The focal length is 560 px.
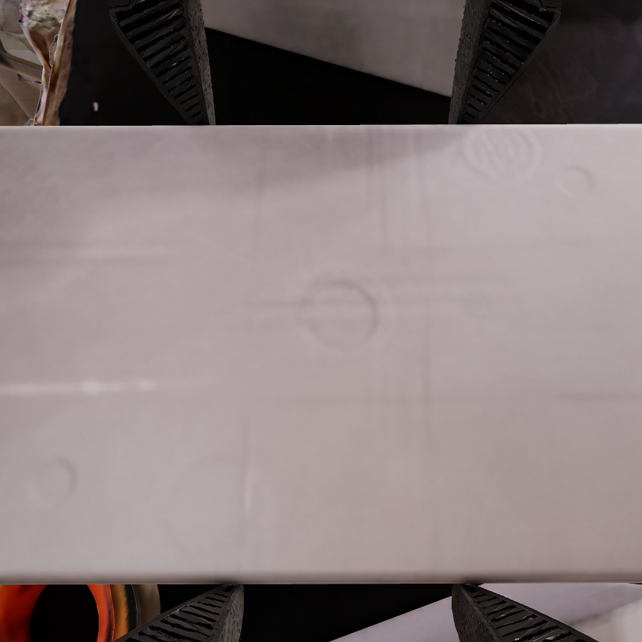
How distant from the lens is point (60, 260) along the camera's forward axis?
19.1cm

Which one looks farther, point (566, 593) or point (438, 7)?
point (438, 7)

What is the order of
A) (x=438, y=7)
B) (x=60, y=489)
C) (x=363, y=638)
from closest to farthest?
(x=60, y=489) < (x=363, y=638) < (x=438, y=7)

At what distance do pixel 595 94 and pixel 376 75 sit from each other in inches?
7.80

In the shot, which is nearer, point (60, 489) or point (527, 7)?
point (60, 489)

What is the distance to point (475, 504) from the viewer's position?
0.535ft

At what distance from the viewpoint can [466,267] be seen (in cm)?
19.1

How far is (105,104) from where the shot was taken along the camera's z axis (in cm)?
50.4

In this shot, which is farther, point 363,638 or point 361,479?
point 363,638

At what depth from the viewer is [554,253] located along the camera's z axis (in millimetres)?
193

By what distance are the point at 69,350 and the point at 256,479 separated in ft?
0.24

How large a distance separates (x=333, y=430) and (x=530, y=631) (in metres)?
0.07

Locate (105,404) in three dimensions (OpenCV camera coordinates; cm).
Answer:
(-6.6, 2.6, 17.3)

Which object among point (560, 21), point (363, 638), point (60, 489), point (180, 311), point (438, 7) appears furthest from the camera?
point (560, 21)

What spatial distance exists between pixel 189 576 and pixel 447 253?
0.421 ft

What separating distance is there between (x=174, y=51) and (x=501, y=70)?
0.12 metres

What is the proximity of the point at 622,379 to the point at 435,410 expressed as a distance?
6.0 cm

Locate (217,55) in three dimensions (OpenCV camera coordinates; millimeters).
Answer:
(-97, -247, 525)

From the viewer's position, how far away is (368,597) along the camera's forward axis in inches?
14.24

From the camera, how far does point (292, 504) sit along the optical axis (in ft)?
0.54

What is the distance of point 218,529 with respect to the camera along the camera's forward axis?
0.526ft

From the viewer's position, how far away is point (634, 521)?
6.36 inches

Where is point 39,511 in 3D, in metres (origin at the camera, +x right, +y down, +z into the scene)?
(-0.081, 0.055, 0.162)
